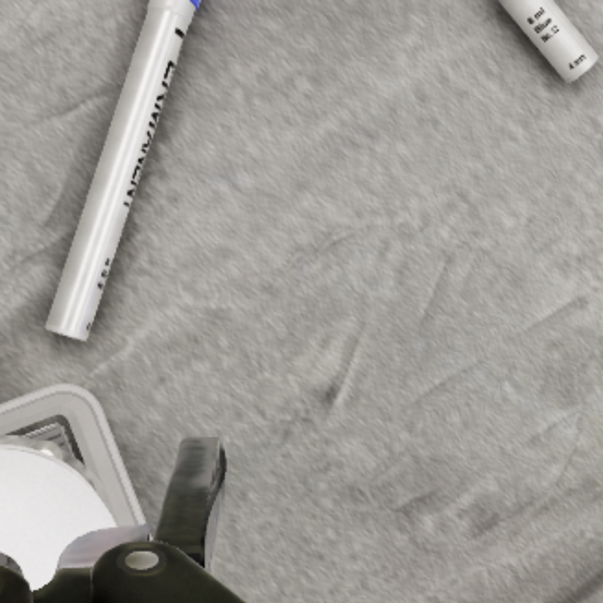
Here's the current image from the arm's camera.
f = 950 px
(1) How far is the pen @ (567,39) from my fingertips? I need it in centimetres.
Solution: 22.5 centimetres
(2) tool tip to the white pen @ (111,214), distance please
I need it in centimetres.
Solution: 17.2 centimetres
